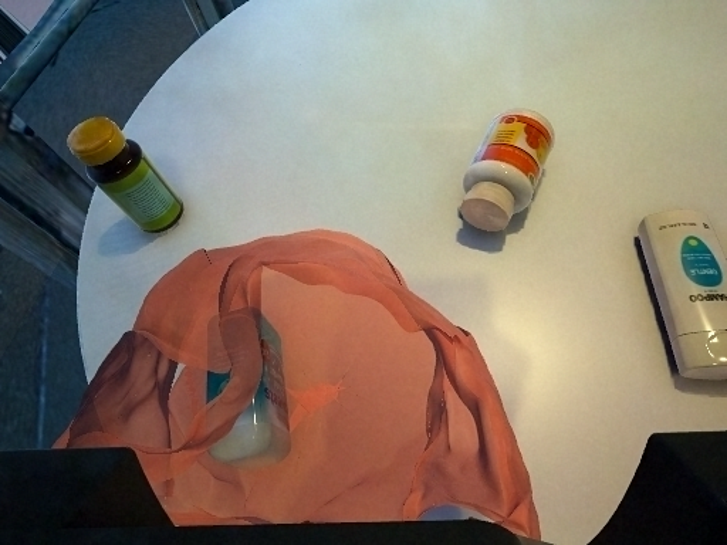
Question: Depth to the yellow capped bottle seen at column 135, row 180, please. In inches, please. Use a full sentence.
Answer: Along the camera's viewing axis, the yellow capped bottle seen at column 135, row 180 is 15.2 in out.

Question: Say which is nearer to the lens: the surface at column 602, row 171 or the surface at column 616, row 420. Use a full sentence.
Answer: Between the surface at column 602, row 171 and the surface at column 616, row 420, the one closer to the camera is the surface at column 616, row 420.

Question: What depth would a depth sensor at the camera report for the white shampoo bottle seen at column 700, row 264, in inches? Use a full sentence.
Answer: The depth of the white shampoo bottle seen at column 700, row 264 is 11.9 in.

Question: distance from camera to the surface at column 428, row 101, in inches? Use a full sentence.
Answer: Looking through the camera, the surface at column 428, row 101 is about 18.7 in away.

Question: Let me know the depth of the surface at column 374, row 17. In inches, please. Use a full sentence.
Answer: From where the picture was taken, the surface at column 374, row 17 is about 22.5 in away.

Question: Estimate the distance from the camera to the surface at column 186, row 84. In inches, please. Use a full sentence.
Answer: The camera's distance to the surface at column 186, row 84 comes out to 22.2 in.

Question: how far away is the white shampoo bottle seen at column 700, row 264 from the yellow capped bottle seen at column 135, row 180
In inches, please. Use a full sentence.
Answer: The white shampoo bottle seen at column 700, row 264 lies at a distance from the yellow capped bottle seen at column 135, row 180 of about 17.3 in.

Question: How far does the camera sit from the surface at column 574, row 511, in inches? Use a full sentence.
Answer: Measured from the camera, the surface at column 574, row 511 is 10.6 in away.

